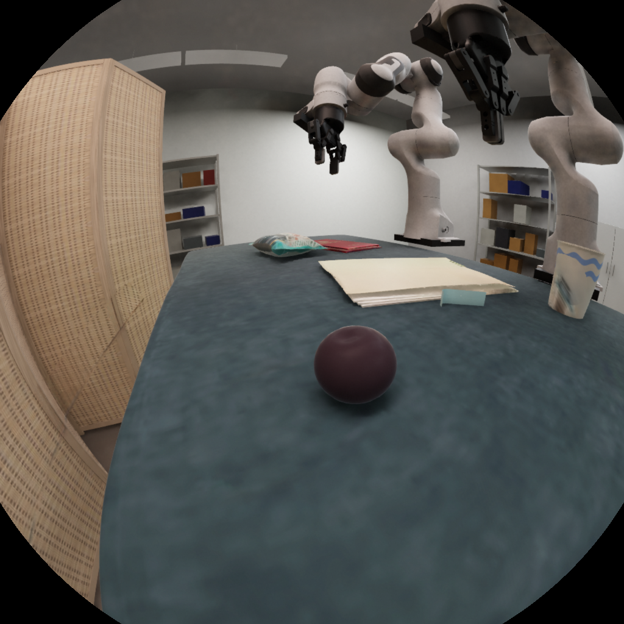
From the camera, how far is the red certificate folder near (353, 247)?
It's about 65.2 centimeters away.
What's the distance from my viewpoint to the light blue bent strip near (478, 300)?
Depth: 26.9 centimeters.
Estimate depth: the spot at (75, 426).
I'd estimate 76.5 centimeters.
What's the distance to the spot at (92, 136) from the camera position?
About 53.7 centimeters from the camera.
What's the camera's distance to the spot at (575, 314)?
About 21.4 centimeters.
